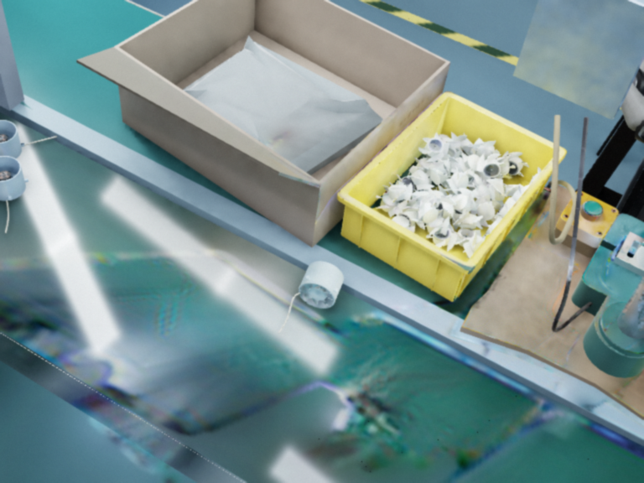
Distance of the beige hose at (556, 141) from camera < 400 mm? Answer yes or no. -> no
Need to know how much deeper the white impeller at (404, 194) is than the cable at (584, 126). I need it in millimetres. Leave out the unit. -> 256
What depth would a depth sensor at the camera report for pixel (532, 387) in millimetres? Leave out the unit. -> 1070
Depth estimate for pixel (44, 210), please. I need it in millimetres. Leave out the unit. -> 1185
Estimate the extra distance from the camera to pixel (392, 77) compared with pixel (30, 428). I need it in millimetres. Leave out the unit. -> 378
